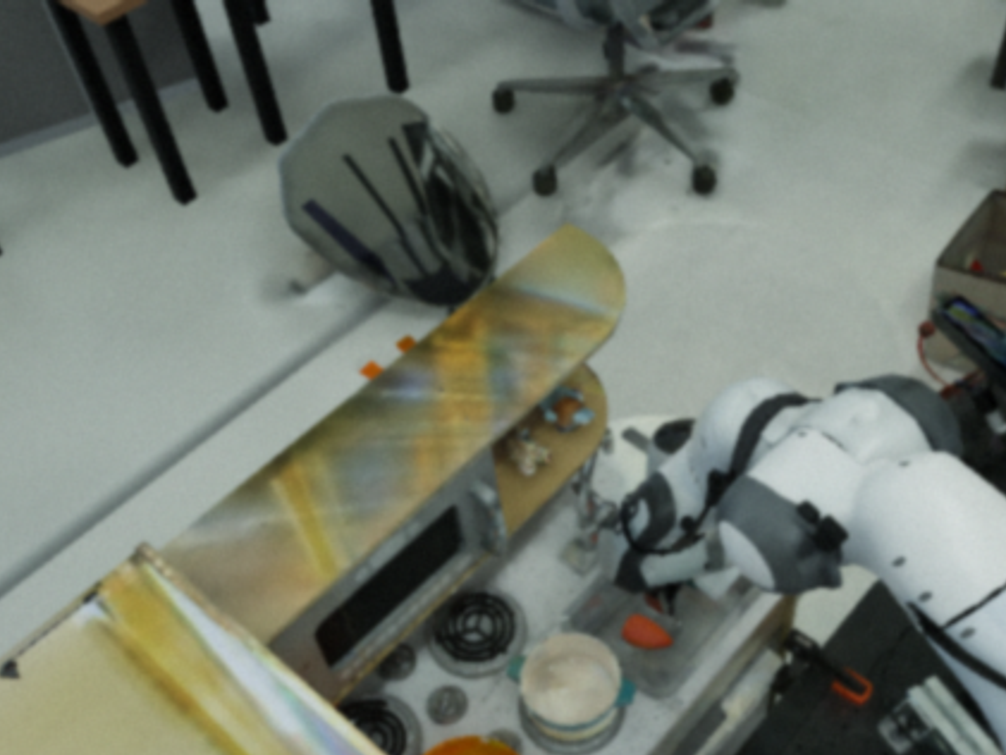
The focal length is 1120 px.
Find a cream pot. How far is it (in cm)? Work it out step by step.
Location: (579, 703)
Opposite edges: (546, 637), (599, 730)
Size in pixels = √((599 − 546)² + (730 − 637)²) = 107 px
True size ≈ 13.0 cm
Distance from the camera = focal length × true size ÷ size in pixels = 1120 × 13.0 ÷ 107 = 136.1 cm
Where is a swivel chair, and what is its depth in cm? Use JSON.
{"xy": [617, 13], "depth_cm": 257.3}
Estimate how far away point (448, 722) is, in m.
1.415
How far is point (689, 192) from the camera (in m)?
2.928
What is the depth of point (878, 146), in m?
2.990
